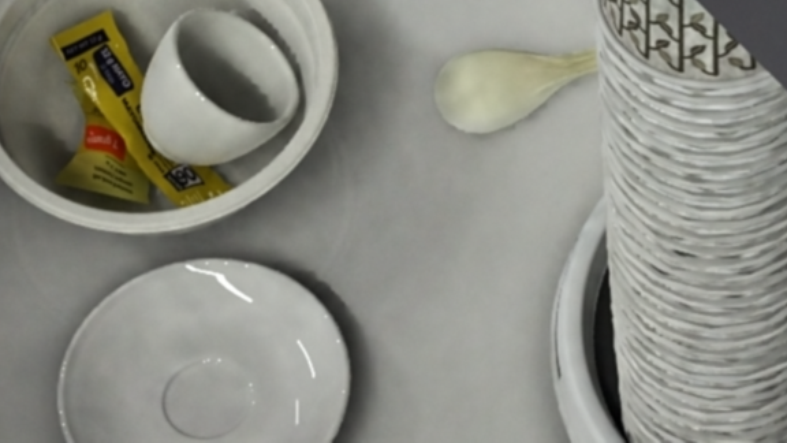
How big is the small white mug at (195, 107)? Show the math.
Actual span ~ 6.8 cm
Endpoints: (155, 148), (267, 36)
Apparent span = sqrt((267 - 155)**2 + (148 - 36)**2) = 158 px
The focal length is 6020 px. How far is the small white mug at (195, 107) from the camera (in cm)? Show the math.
Depth = focal length * actual span / apparent span = 6020 * 6.8 / 158 = 259.1 cm
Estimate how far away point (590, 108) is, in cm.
257.5
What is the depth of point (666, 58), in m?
2.189
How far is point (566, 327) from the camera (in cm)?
247.8
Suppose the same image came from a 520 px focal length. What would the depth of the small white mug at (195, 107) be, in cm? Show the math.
Depth = focal length * actual span / apparent span = 520 * 6.8 / 158 = 22.4 cm
